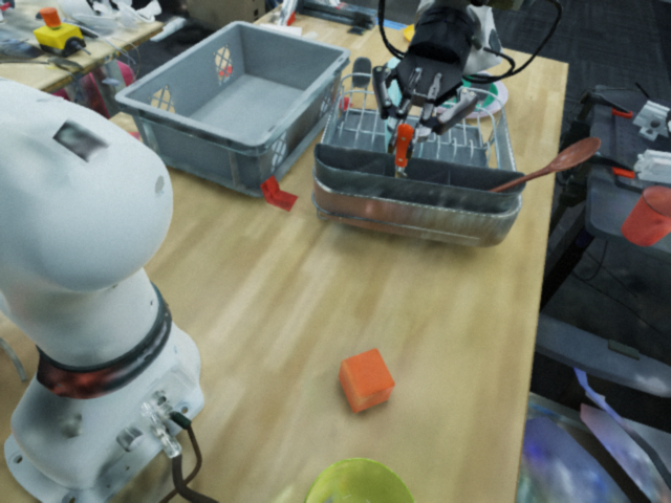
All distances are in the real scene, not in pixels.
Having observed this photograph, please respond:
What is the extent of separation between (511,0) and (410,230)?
307 millimetres

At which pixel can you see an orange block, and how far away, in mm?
(356, 371), 487 mm

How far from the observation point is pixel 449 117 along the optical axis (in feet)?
1.540

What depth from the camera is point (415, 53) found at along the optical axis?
0.495 meters

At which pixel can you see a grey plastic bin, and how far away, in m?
[246,135], 0.854 m

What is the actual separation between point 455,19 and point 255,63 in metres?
0.635

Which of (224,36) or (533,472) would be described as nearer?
(533,472)

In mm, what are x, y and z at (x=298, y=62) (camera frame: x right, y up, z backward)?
(-86, 436, -936)

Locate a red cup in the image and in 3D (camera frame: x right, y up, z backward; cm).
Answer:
[654, 219], at (52.3, 5.2, -66.5)

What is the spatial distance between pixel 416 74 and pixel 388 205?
179 mm

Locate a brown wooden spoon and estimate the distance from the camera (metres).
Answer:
(580, 152), 0.536 metres

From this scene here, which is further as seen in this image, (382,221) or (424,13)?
(382,221)

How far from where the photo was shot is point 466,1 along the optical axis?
1.506ft

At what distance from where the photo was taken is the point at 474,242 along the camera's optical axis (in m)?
0.615

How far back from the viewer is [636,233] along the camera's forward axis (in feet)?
2.300

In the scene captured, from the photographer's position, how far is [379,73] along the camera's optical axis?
1.615ft

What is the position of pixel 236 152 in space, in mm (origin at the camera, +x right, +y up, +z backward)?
(-168, 168, -689)

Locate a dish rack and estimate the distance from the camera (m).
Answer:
(455, 230), 0.601 m

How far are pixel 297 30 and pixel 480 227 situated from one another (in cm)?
88.6

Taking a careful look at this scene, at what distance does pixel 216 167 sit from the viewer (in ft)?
2.437

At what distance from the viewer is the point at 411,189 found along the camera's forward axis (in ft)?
1.873

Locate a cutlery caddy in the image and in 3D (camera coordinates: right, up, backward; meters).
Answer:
(442, 175), at (0.160, 0.113, -0.606)
